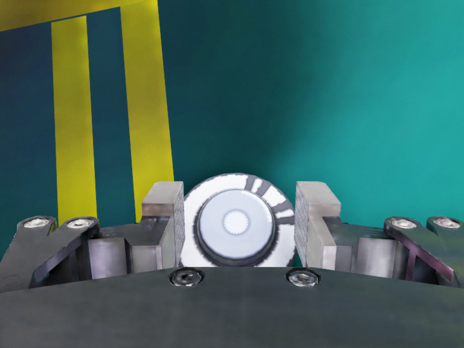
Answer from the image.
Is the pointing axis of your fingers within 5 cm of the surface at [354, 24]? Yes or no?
No.
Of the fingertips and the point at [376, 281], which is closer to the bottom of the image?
The point at [376, 281].
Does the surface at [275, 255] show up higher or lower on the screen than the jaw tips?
Lower.
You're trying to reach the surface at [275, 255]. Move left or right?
Right.
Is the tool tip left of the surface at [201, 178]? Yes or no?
No.
